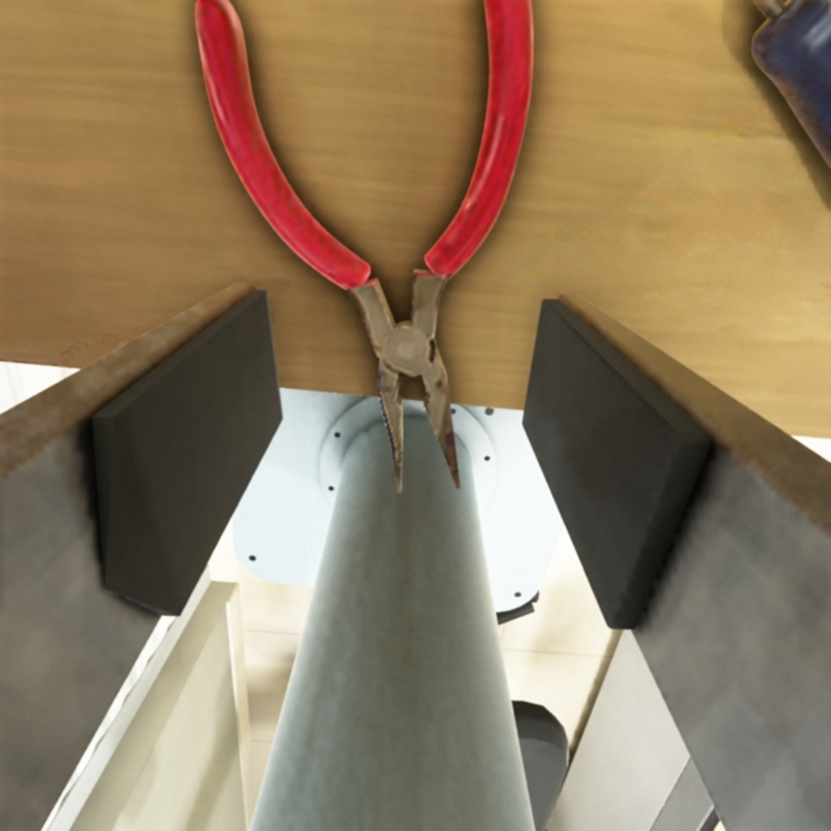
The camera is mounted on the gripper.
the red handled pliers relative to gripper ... 2.2 cm to the right, 4.5 cm up, 2.5 cm forward
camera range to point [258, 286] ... 11.9 cm
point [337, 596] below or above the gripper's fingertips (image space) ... below
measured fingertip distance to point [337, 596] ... 29.3 cm
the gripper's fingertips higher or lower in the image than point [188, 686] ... higher
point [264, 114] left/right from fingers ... 3.3 cm to the left
